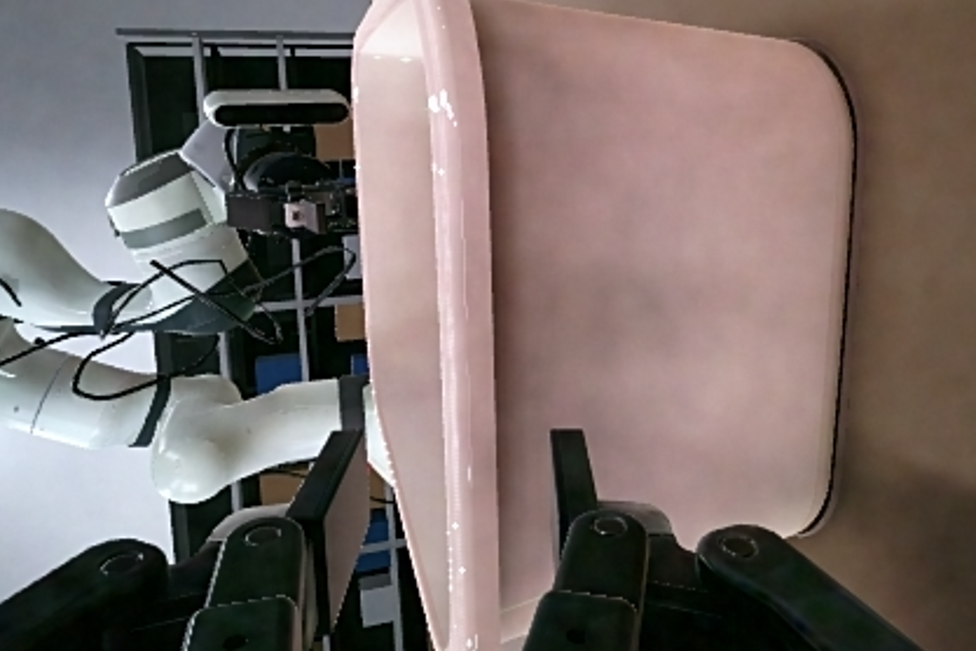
Left or right: which way must the jaws travel to line up with the spot at column 717, row 136?

Right.

Tell me whether the jaws would still fall short of the pink bin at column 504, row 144 once pushed 79 mm along their axis.

No.

How far must I translate sideways so my jaws align with the pink bin, in millimeters?

10 mm to the right.

vertical offset of the pink bin from the tool axis in the tool frame, in millimeters?

68 mm up.

How much left-right adjustment before the fingers are lined up with the spot at column 406, row 413, in millimeters?

53 mm to the left.

